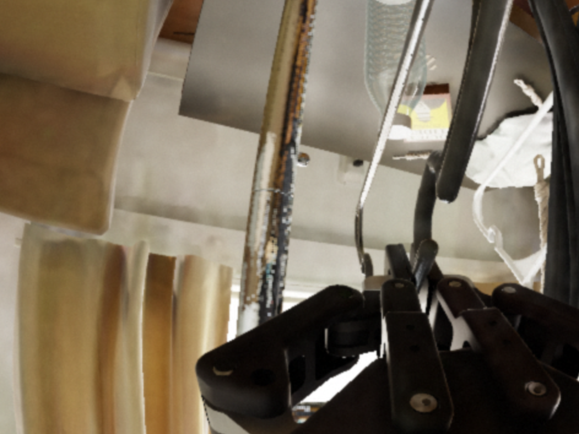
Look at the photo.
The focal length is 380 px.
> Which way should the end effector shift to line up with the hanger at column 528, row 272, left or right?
Right, as far as I can tell.
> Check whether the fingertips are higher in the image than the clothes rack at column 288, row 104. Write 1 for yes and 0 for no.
0.
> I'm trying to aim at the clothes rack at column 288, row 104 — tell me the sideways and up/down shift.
You'd go 5.9 cm to the left and 6.7 cm up.
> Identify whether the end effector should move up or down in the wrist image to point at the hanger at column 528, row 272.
Looks like down.
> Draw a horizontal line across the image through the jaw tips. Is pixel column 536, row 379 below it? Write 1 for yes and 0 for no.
1.
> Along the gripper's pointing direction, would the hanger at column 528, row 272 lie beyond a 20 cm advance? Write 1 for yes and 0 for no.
0
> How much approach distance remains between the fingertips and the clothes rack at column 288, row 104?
Looks like 6.1 cm.
